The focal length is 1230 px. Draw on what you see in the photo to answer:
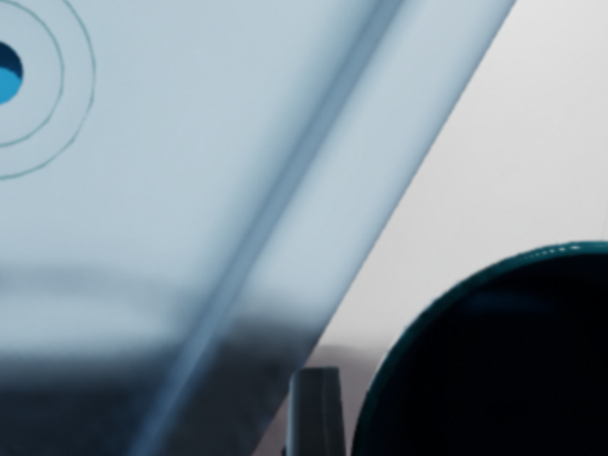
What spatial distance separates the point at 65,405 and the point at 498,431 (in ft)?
0.59

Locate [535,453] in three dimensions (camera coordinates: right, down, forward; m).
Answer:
(0.035, 0.034, 0.184)

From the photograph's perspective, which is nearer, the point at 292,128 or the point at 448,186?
the point at 292,128

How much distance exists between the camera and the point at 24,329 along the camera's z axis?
0.34 meters

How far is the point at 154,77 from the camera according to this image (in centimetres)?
32.9

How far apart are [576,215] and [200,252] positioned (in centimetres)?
11.9

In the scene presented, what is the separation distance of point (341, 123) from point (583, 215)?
0.13m

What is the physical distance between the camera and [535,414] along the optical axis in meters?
0.18

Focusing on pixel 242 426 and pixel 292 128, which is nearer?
pixel 242 426

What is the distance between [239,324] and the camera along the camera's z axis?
0.908 ft

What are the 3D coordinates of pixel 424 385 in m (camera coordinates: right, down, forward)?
(0.018, 0.024, 0.184)

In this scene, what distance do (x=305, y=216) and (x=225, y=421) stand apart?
50 mm

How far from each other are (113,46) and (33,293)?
0.229 ft

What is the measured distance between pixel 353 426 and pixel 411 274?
51 millimetres

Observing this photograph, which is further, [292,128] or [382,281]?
[382,281]

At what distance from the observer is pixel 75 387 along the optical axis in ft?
1.11

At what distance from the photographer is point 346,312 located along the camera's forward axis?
376mm

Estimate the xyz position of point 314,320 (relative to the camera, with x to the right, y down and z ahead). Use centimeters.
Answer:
(0.2, 2.1, 27.7)

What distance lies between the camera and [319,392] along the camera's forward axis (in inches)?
5.98

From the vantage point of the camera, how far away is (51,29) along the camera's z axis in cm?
32.9

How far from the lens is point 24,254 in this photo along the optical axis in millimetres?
334

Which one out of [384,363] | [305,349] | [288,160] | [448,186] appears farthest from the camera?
[448,186]

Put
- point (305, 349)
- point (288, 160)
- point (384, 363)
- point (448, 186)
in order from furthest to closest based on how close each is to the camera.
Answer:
point (448, 186)
point (288, 160)
point (305, 349)
point (384, 363)
